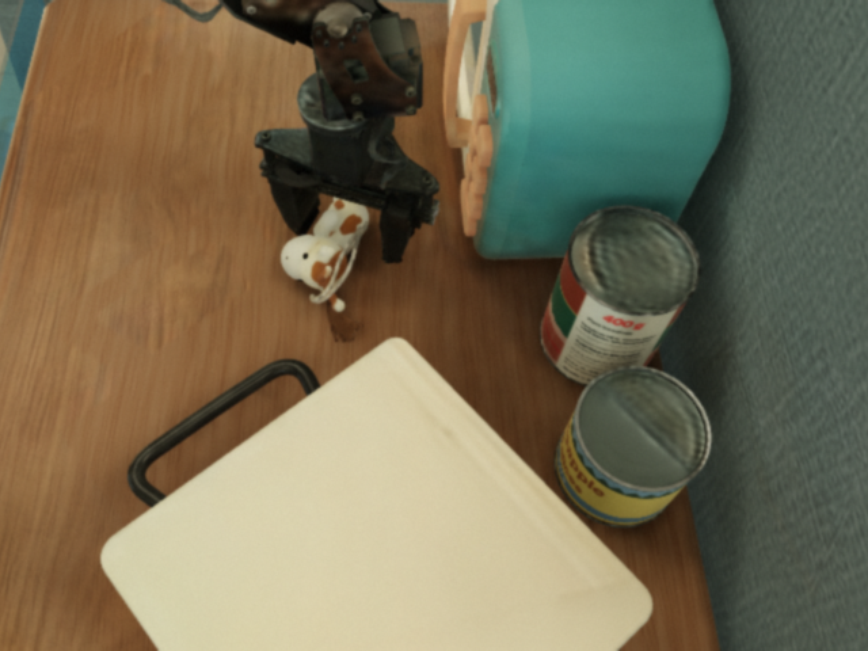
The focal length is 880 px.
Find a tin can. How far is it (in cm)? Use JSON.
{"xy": [629, 483], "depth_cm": 39.6}
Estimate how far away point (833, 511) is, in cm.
34.4
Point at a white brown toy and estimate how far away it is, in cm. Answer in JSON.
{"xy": [309, 259], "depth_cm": 48.2}
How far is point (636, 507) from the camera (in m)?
0.414
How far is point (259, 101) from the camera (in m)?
0.575
